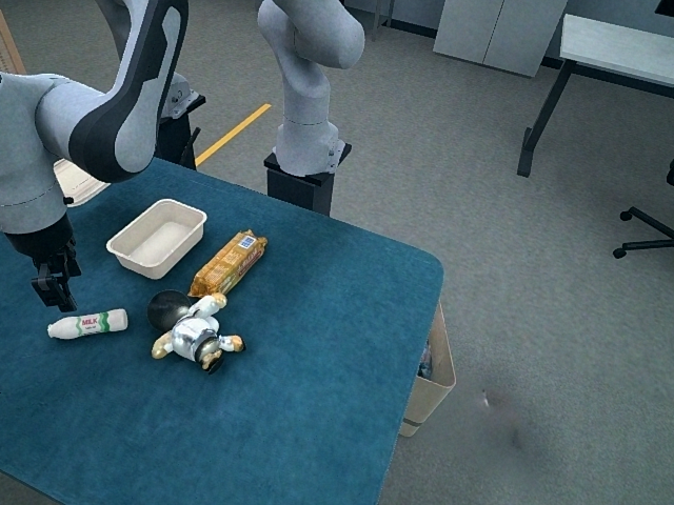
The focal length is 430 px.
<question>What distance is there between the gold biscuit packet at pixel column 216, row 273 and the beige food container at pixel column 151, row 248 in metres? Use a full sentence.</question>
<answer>The beige food container at pixel column 151, row 248 lies at a distance from the gold biscuit packet at pixel column 216, row 273 of about 0.190 metres.</answer>
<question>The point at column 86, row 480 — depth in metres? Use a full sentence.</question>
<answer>The estimated depth of the point at column 86, row 480 from the camera is 0.603 metres.</answer>
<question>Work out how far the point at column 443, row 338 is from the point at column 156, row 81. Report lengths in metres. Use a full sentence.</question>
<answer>The point at column 443, row 338 and the point at column 156, row 81 sit about 1.042 metres from each other.</answer>
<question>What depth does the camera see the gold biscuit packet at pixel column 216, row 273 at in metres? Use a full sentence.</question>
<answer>The scene depth at the gold biscuit packet at pixel column 216, row 273 is 0.822 metres.</answer>
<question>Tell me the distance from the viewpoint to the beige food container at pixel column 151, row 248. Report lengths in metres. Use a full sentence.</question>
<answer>From the lens, the beige food container at pixel column 151, row 248 is about 0.911 metres away.</answer>
